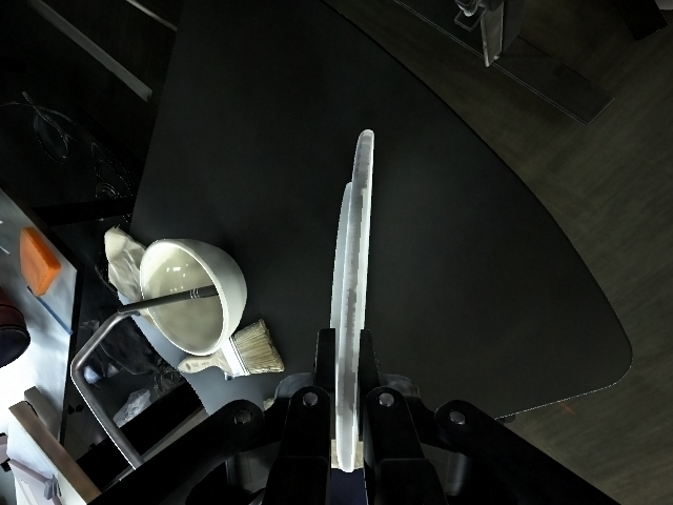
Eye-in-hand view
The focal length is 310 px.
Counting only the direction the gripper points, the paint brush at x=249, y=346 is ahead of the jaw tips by 21.1 cm.
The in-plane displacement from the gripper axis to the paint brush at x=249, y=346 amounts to 11.0 cm to the left and 14.3 cm down.
